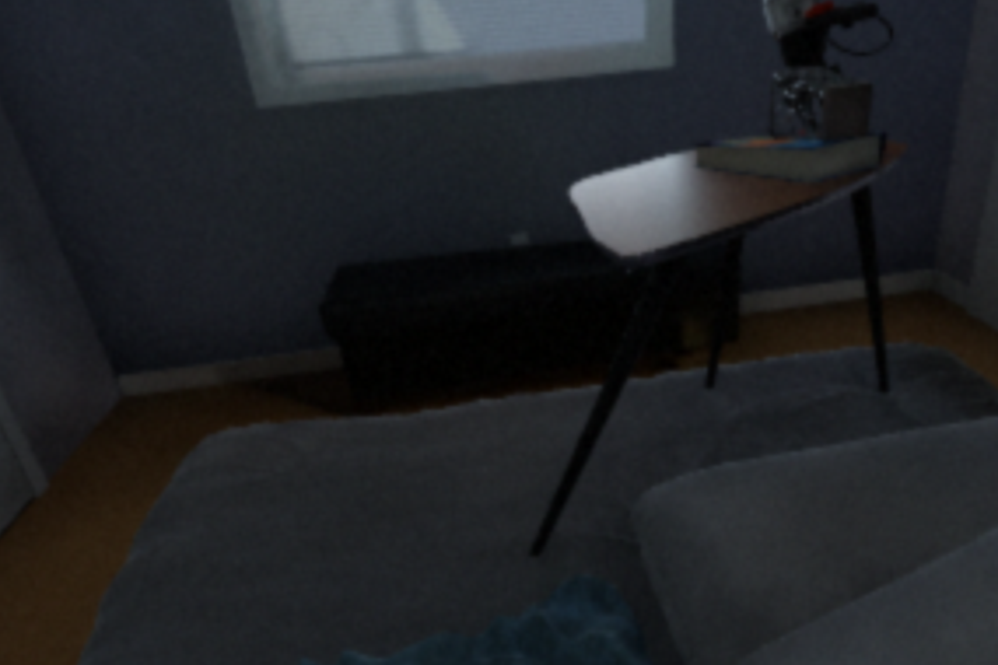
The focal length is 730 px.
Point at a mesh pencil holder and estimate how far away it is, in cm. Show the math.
Location: (838, 110)
Opposite edges: (770, 105), (871, 105)
Apparent size = 871 − 770 = 101 px
True size ≈ 14.5 cm
Depth = focal length × true size / apparent size = 730 × 14.5 / 101 = 104.8 cm
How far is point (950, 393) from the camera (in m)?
1.438
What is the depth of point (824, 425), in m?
1.329
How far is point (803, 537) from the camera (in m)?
0.795
